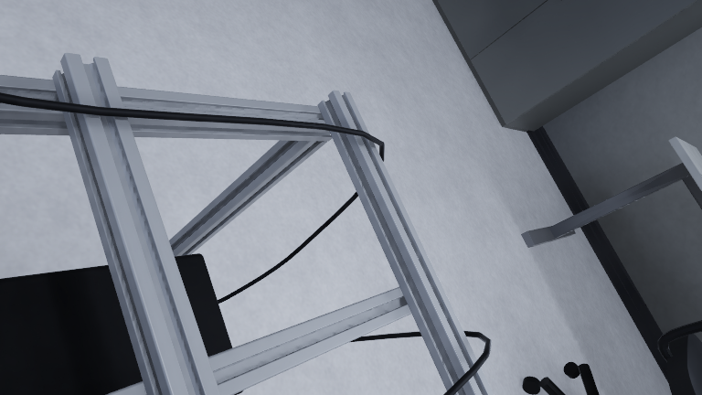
Q1. From the camera's point of view, which is nearer: the spot at column 54, row 290 or the spot at column 157, row 125?
A1. spot at column 157, row 125

Q2. From the camera's point of view, which is nearer: the spot at column 27, row 389 or the spot at column 272, row 350?
A2. spot at column 272, row 350

Q3. Tell me the distance between the camera and the spot at column 128, row 154. Use metres.
A3. 0.226

